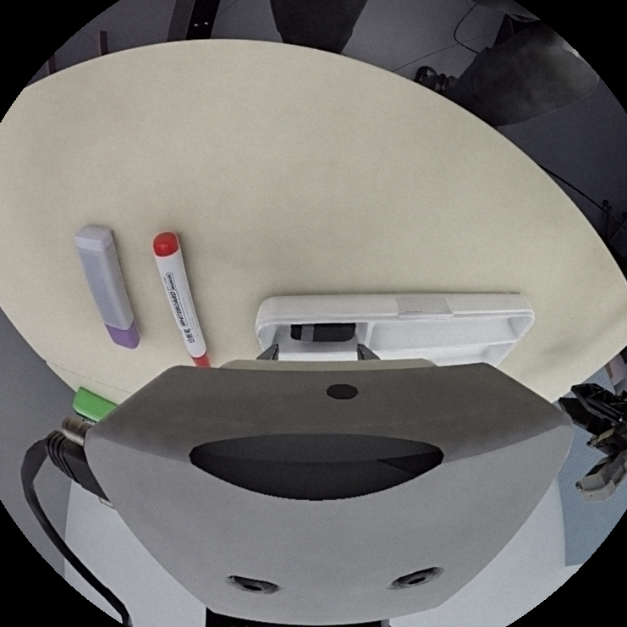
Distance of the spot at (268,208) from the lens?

4.3 in

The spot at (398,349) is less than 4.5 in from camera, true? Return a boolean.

False

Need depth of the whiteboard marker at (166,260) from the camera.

4.4 in

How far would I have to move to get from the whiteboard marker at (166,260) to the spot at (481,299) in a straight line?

7.4 in

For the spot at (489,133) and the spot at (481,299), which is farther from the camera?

The spot at (481,299)

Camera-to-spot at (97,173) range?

3.3 in

